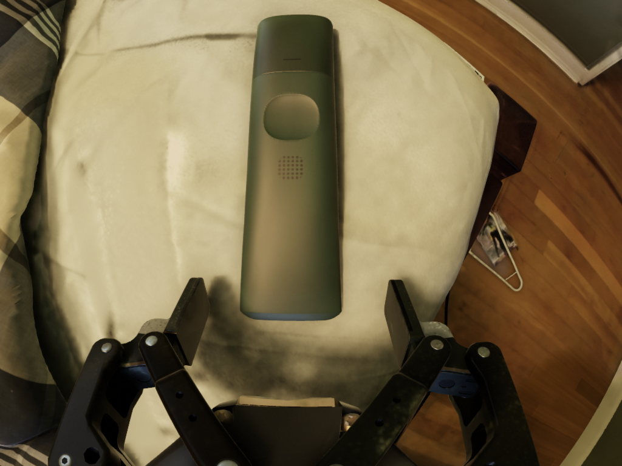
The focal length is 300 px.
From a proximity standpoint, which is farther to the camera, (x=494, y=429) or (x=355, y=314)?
(x=355, y=314)

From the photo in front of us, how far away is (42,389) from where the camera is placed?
108mm

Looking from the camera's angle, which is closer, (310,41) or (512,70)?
(310,41)

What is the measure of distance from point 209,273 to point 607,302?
142.5 centimetres

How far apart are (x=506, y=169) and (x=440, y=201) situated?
22.9 centimetres

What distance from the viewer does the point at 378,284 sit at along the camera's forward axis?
0.154 metres

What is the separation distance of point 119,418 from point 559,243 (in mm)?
1167

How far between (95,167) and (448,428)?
3.433 ft

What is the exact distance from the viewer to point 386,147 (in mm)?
169

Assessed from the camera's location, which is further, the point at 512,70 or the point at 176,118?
the point at 512,70

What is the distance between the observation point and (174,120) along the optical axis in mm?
166

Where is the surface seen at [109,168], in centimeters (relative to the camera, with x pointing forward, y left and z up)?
(15.3, 12.4, 3.9)

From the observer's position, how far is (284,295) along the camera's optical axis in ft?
0.461

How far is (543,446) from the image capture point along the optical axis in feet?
2.356

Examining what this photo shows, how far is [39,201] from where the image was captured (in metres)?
0.147

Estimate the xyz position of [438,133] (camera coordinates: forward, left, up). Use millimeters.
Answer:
(175, -82, 64)

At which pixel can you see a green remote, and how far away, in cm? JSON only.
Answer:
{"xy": [282, 218], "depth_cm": 14.0}

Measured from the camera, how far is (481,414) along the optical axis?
73mm
